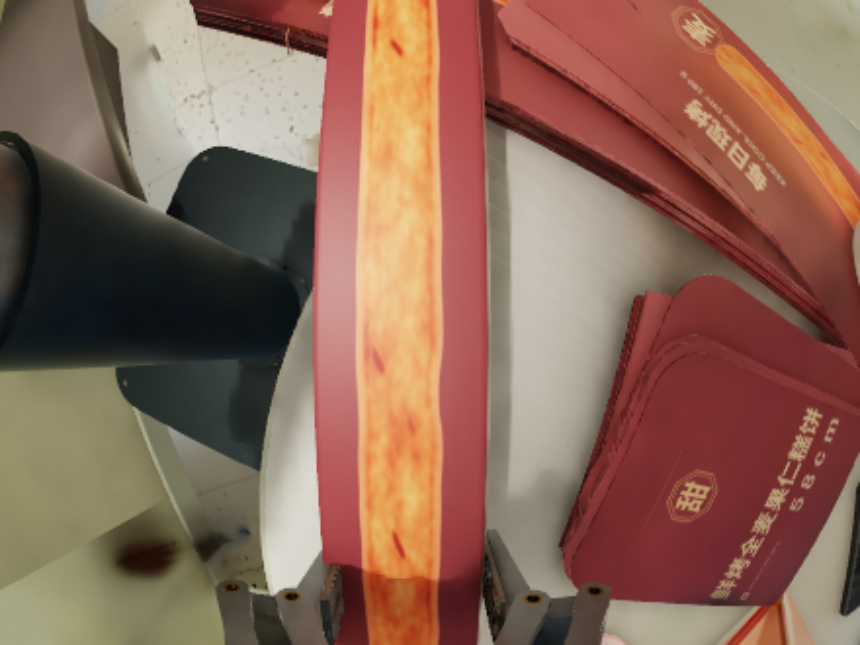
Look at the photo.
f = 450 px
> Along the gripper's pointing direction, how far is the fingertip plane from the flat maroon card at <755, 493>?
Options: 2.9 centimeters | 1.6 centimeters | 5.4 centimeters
2.9 centimeters
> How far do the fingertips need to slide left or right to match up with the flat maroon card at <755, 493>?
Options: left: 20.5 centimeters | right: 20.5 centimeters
right: 20.5 centimeters
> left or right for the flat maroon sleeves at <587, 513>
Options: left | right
right
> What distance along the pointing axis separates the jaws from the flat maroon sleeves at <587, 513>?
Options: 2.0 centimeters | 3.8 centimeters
3.8 centimeters
